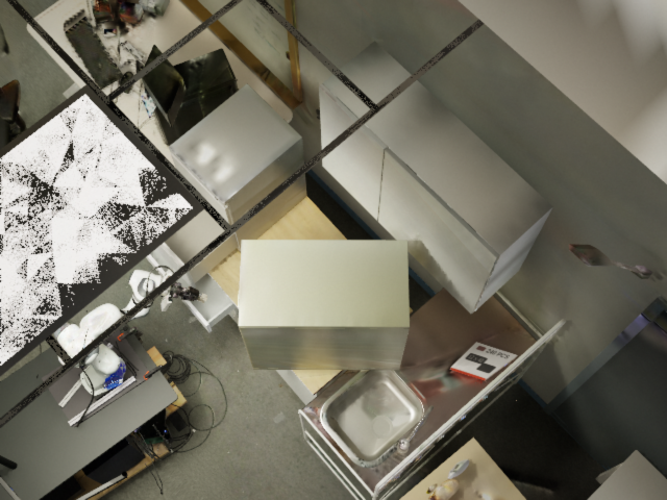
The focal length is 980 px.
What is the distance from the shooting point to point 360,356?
450.8cm

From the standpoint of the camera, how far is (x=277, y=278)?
13.462ft

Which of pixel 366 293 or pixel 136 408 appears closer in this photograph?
pixel 366 293

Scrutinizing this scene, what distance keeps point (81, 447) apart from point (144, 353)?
53.9 cm

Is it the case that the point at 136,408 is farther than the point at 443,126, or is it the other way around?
the point at 136,408

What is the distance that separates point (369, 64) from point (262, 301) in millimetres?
1066

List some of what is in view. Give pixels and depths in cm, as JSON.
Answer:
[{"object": "keyboard", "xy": [106, 74], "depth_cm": 550.8}, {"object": "black box", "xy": [163, 77], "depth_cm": 488.1}, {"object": "wall cupboard door", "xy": [464, 265], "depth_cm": 399.8}, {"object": "beige filing cabinet", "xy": [297, 290], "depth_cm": 408.6}]

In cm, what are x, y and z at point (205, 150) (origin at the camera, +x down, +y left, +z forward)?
(-44.7, 57.4, 440.7)

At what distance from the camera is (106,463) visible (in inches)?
195.50

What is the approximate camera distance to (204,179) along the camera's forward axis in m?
4.358

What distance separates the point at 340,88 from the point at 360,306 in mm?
898

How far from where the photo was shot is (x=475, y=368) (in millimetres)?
4705

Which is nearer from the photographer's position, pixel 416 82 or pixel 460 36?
pixel 460 36

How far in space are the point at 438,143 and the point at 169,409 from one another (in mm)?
2495

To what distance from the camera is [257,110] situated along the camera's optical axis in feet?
14.682

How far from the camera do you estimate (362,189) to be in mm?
4377

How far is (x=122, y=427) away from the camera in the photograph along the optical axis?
15.681ft

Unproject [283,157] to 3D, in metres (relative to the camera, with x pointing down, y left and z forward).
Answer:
(-0.419, 0.225, 4.449)
